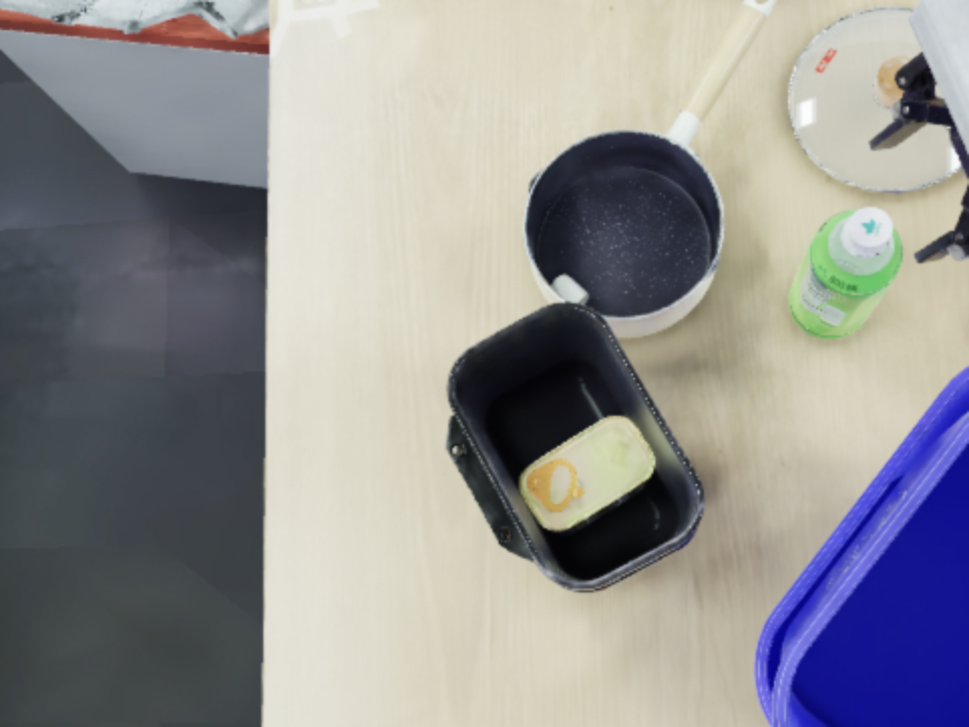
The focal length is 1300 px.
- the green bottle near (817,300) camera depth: 1008 millimetres.
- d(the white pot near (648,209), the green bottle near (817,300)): 191 millimetres.
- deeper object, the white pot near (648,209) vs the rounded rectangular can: The white pot.
